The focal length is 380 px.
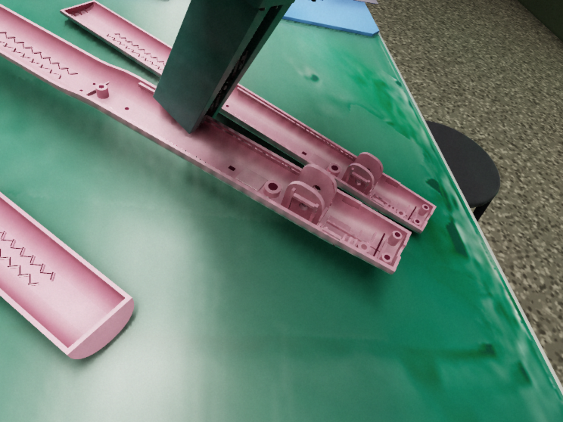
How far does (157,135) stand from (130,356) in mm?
91

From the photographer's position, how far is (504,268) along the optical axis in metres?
1.449

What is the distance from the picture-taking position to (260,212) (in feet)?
0.663

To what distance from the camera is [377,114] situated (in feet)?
0.931

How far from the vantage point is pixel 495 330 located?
0.185 metres

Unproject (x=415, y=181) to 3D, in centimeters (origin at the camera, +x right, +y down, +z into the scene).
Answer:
(8.6, -1.9, 24.3)

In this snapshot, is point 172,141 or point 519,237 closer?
point 172,141

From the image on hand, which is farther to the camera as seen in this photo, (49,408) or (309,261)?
(309,261)

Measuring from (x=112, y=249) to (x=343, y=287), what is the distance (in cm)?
11.0

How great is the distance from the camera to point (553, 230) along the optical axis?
1.647 metres

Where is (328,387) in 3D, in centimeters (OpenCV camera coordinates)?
(1.9, 7.1, 15.2)

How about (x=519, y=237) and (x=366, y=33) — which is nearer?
(x=366, y=33)

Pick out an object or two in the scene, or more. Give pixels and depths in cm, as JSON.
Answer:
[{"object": "pink plastic rail", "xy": [44, 274], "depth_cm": 15.5}]

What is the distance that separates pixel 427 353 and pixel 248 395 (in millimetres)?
83

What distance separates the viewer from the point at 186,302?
0.162 metres

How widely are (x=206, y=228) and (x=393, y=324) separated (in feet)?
0.333

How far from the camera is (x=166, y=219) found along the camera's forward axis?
0.614ft

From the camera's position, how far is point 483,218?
1606 millimetres
